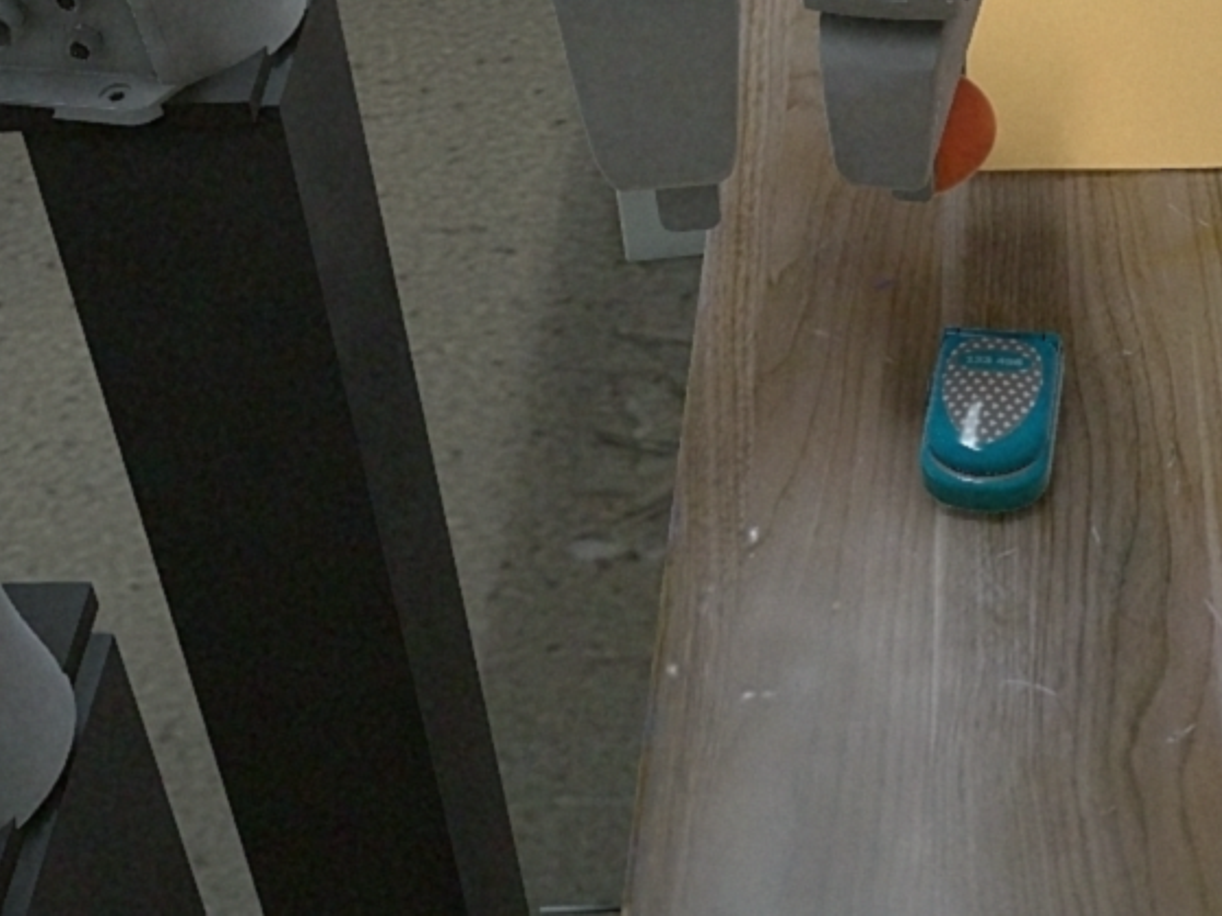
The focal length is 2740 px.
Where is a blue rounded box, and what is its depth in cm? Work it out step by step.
Pixel: (1013, 436)
Edge pixels: (927, 414), (1055, 425)
Size in the image = √((1055 - 927)² + (425 - 414)²) = 128 px
True size ≈ 5.3 cm
Depth = focal length · true size / size in the image = 2740 · 5.3 / 128 = 113.5 cm
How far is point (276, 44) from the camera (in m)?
1.419
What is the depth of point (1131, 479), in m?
1.114
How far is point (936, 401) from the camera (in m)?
1.125
